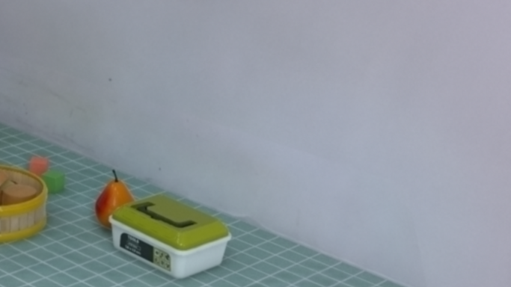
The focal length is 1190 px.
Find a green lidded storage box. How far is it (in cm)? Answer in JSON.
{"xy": [179, 243], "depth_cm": 200.0}
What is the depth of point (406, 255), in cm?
206.6
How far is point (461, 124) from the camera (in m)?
1.926
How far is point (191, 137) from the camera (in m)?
2.332
